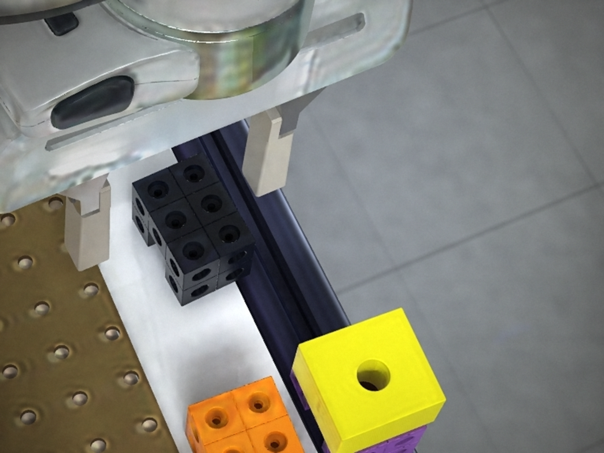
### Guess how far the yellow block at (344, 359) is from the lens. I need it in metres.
around 0.663 meters

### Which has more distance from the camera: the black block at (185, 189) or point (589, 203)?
point (589, 203)

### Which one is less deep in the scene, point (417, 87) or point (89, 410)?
point (89, 410)

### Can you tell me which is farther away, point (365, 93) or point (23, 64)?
point (365, 93)

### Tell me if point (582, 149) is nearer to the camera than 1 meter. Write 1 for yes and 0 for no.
0

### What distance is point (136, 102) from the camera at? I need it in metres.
around 0.536 meters

